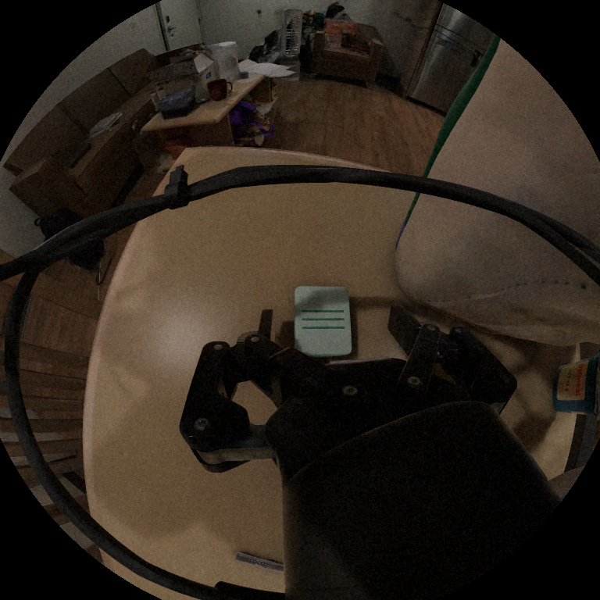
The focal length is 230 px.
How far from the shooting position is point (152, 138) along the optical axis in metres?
0.91

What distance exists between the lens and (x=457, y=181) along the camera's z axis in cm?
9.4

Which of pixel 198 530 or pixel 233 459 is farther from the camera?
pixel 198 530

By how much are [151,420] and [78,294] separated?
0.874 ft

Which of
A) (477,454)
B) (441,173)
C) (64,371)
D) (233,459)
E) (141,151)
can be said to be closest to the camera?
(477,454)

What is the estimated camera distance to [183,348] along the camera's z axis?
167 millimetres

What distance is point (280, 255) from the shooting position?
194 millimetres

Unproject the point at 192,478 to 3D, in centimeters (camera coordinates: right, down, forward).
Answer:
(-9.0, 14.9, 13.4)

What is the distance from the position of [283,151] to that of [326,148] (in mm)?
1394

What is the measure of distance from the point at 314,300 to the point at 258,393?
0.08 m

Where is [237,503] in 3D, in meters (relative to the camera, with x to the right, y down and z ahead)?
(-0.051, 0.169, 0.130)

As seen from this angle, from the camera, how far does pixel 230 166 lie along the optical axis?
8.93 inches

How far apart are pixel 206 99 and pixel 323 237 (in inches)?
53.24

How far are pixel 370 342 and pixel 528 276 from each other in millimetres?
129

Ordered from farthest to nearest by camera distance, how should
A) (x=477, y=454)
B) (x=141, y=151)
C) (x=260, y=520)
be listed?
(x=141, y=151), (x=260, y=520), (x=477, y=454)

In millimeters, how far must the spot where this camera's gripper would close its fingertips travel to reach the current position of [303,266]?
47

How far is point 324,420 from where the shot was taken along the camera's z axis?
67 mm

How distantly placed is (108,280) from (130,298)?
4.026 ft

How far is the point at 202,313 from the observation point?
0.578 ft

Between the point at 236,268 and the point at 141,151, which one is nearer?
the point at 236,268

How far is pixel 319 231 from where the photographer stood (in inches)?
8.02

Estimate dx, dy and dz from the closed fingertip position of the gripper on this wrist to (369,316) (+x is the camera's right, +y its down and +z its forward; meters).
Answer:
(0.034, 0.005, 0.010)

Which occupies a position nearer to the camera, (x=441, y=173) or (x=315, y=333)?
(x=441, y=173)

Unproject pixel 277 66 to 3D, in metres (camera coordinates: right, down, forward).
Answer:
(-0.163, -1.704, 1.029)

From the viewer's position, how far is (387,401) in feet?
0.24

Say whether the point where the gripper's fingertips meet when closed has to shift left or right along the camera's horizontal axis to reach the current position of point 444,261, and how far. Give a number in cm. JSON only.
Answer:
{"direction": "right", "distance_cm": 6.9}

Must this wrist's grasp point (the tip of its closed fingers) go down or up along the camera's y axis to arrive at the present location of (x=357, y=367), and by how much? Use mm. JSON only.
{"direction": "down", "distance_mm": 20}
